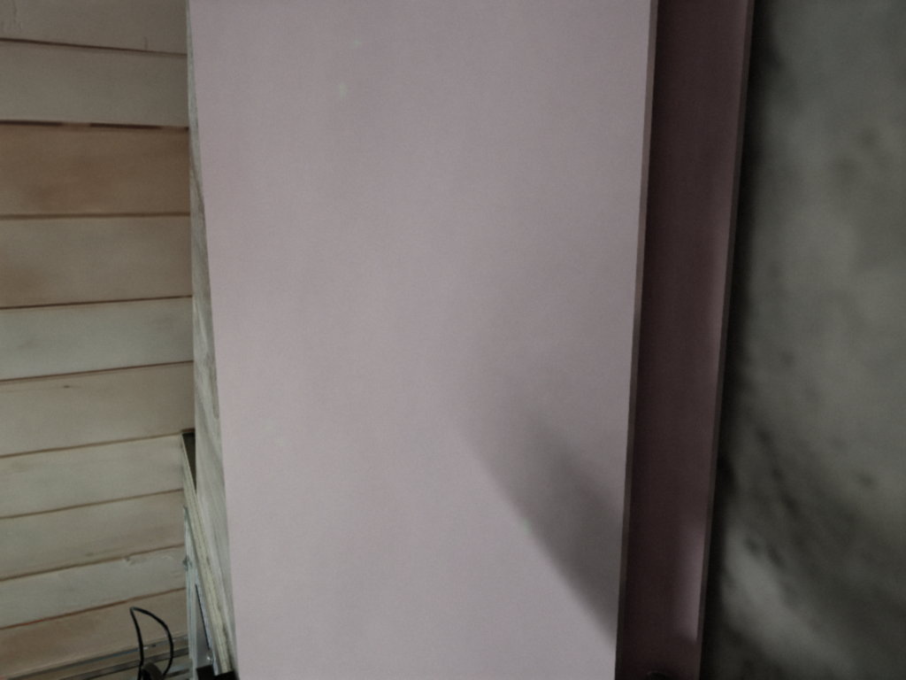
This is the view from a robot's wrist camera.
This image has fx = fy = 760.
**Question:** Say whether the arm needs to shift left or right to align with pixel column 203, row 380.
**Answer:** left

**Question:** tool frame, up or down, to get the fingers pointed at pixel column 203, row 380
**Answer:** down

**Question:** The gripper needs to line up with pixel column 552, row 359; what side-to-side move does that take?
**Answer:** 0.016m to the right

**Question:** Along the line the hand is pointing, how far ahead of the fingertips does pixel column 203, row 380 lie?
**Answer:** 0.374m

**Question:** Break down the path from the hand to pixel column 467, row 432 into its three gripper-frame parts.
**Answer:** 0.007m to the right; 0.024m up; 0.029m forward

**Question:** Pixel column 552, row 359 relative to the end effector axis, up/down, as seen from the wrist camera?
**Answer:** 0.043m up

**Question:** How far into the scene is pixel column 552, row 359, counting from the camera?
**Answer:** 0.090m

